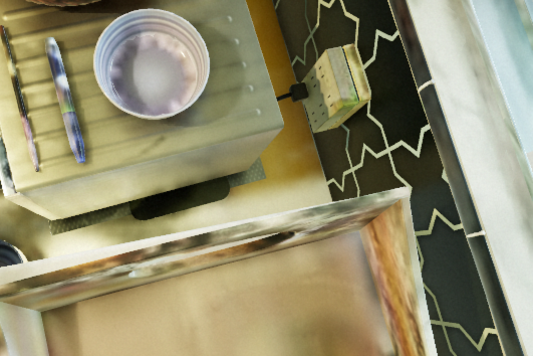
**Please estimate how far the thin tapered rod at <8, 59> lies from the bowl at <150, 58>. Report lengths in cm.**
14.9

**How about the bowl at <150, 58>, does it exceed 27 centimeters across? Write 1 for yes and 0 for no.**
0

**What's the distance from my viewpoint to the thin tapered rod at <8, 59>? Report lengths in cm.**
50.4

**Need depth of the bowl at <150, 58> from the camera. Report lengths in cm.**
52.4

